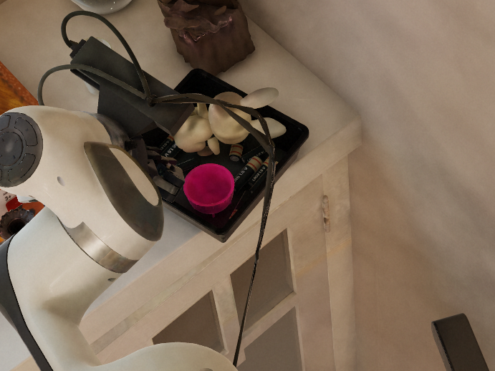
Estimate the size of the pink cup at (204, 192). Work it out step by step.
True span ≈ 5.9 cm
Edges: (190, 203), (230, 172)
Span in the image = √((230 - 190)² + (203 - 172)²) = 51 px
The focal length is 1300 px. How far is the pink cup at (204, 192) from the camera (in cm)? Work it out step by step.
Depth = focal length × true span / span in the image = 1300 × 5.9 / 51 = 150.4 cm
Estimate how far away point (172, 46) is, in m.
1.656
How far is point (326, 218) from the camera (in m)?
1.716
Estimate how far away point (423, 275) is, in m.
1.681
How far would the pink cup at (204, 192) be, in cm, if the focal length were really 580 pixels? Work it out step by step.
Depth = focal length × true span / span in the image = 580 × 5.9 / 51 = 67.1 cm
